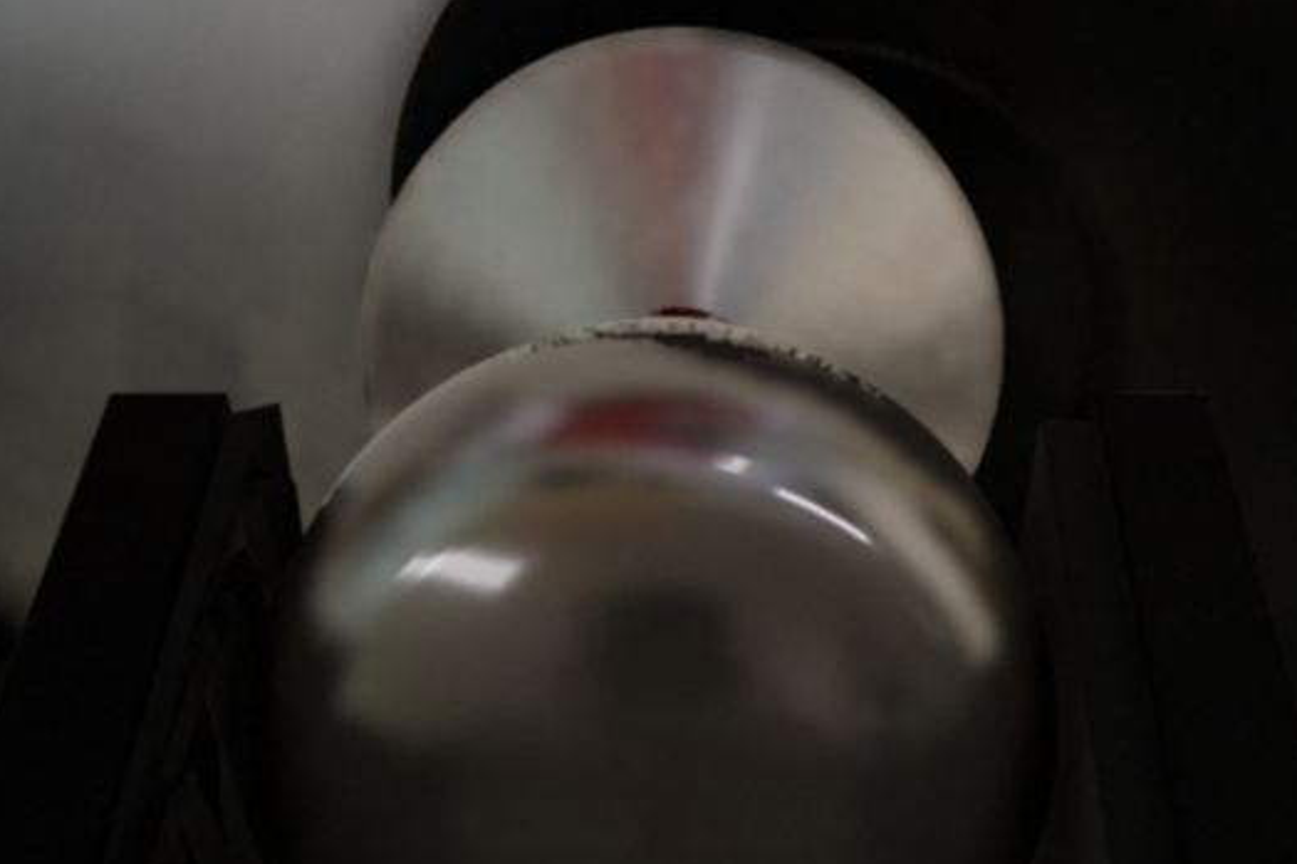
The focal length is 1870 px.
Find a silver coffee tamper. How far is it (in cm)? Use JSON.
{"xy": [810, 672], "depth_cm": 9.0}
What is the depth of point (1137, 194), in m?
0.197
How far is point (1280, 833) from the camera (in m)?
0.084
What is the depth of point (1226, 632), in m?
0.092
